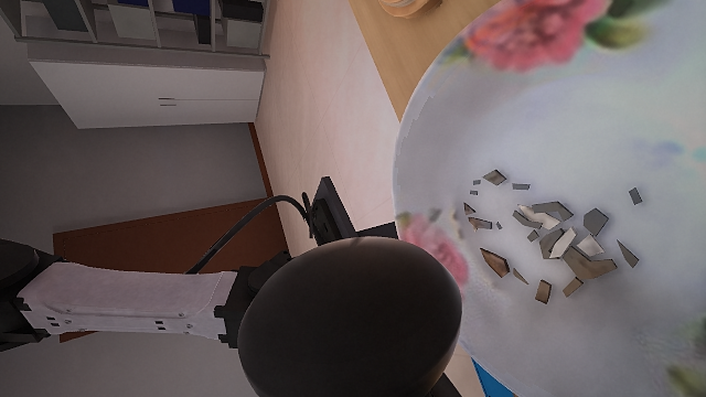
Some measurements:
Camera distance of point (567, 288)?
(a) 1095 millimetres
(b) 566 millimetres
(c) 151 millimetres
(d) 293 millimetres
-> c
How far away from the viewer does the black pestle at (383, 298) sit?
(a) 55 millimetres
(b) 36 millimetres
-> a
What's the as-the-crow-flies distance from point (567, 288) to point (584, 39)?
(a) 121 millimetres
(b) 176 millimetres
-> a
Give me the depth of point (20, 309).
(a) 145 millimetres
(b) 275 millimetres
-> b
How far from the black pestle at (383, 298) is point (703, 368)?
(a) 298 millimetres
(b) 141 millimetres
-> b
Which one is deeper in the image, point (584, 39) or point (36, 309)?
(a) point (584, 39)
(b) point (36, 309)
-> b
